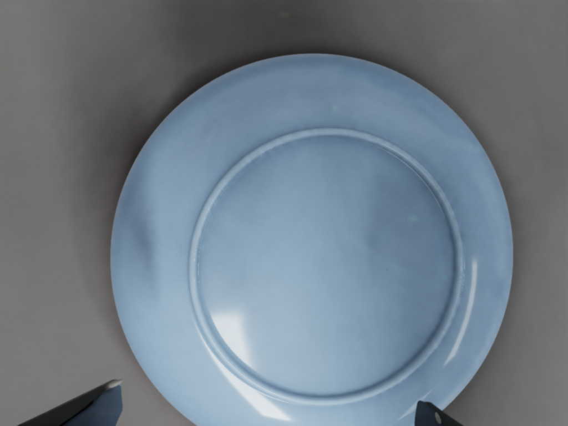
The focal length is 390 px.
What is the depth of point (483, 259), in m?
0.17
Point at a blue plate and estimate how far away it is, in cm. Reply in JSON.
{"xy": [369, 251], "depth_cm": 16.8}
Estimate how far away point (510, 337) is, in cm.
21.1
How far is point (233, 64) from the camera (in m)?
0.19
